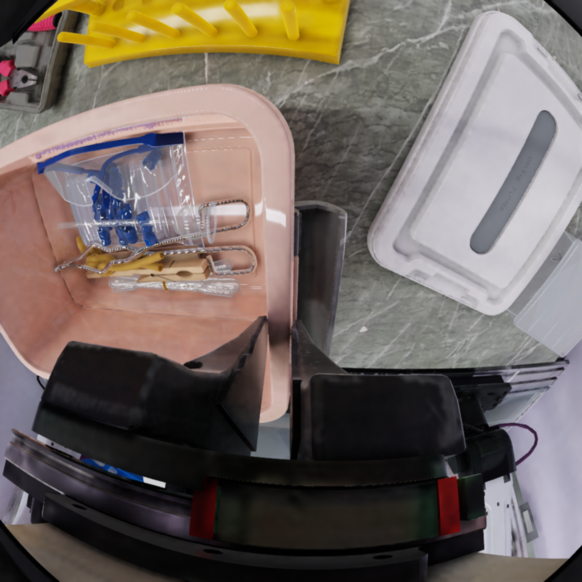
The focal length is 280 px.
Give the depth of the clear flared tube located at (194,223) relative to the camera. Approx. 21.9 centimeters.
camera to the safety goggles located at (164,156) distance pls Approx. 19.3 centimeters.
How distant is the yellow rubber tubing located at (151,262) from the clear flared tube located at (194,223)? Approx. 7.3 centimeters.
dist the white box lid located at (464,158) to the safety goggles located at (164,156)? Approx. 24.9 centimeters.
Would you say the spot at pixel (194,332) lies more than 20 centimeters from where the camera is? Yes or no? Yes.
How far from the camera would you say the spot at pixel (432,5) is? Approx. 13.0 centimeters.
